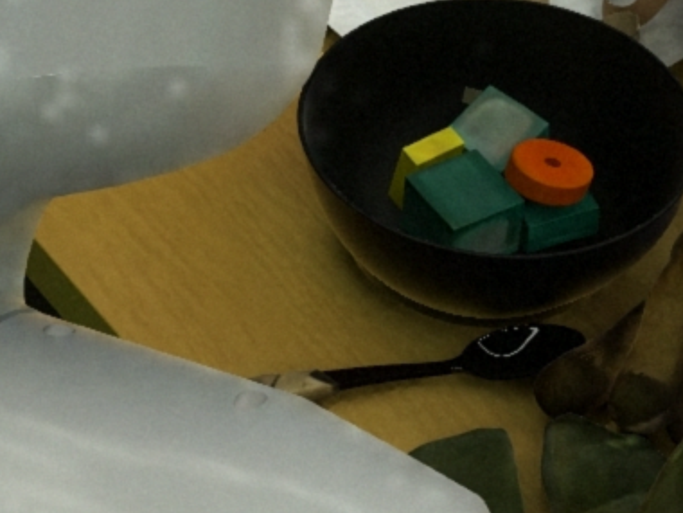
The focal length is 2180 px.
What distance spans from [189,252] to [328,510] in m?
0.526

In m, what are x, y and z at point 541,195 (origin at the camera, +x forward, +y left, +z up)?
(0.933, -0.086, 0.026)

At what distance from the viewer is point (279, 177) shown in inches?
39.10

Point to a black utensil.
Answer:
(520, 351)

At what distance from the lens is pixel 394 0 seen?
1.091 meters

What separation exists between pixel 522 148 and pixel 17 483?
540 millimetres

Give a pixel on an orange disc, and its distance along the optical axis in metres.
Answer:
[552,177], 0.934 metres

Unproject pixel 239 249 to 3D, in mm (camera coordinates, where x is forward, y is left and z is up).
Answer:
(957, 44, 3)

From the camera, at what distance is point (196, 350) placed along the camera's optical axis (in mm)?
910

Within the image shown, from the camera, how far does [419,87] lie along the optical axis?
99.4 centimetres

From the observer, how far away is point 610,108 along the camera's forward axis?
0.981 metres

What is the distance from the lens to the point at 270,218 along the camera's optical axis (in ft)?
3.189

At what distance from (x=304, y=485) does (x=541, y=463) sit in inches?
16.56

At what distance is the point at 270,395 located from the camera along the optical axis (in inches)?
18.25

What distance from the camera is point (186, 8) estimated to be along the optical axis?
40.9 centimetres

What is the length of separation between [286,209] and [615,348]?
174 mm
